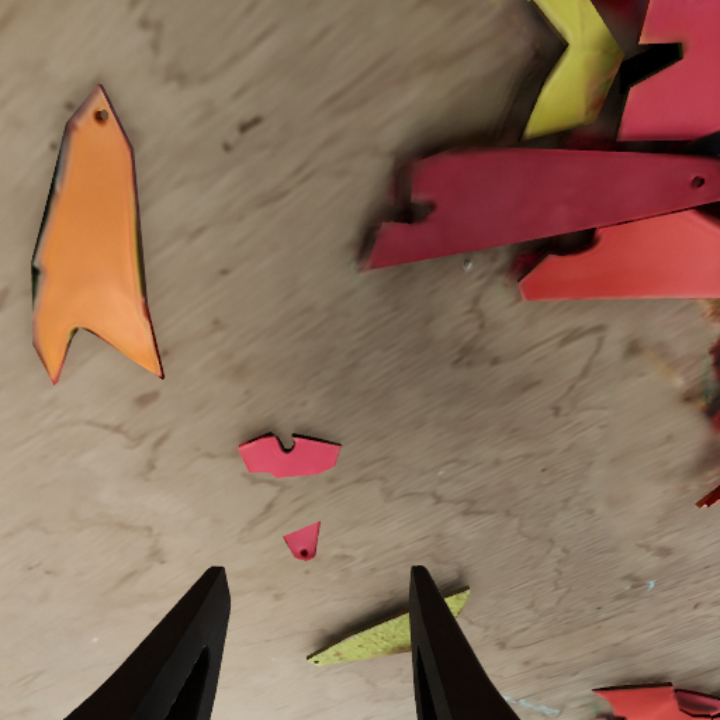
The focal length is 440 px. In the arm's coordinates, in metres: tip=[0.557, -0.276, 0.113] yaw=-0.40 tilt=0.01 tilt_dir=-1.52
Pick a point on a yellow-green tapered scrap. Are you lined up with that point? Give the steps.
Yellow-green tapered scrap: at (397, 641)
Going straight down, the gripper lands at: (330, 452)
Offset right in the picture: about 0.026 m
Offset up in the picture: about -0.097 m
Picture right, in the arm's axes = (cos(yaw), sin(yaw)) = (cos(-0.40), sin(-0.40)) = (0.921, -0.389)
Picture up, in the arm's axes = (-sin(yaw), cos(yaw)) = (0.389, 0.921)
Move = offset right * picture right + offset up * picture up = 0.026 * (0.921, -0.389) + (-0.097) * (0.389, 0.921) = (-0.014, -0.099) m
New position = tip + move = (0.557, -0.276) + (-0.014, -0.099) = (0.543, -0.375) m
Length of the move = sqrt((-0.014)^2 + (-0.099)^2) = 0.100 m
Lined up (within 0.02 m)? 0.100 >= 0.02, so no
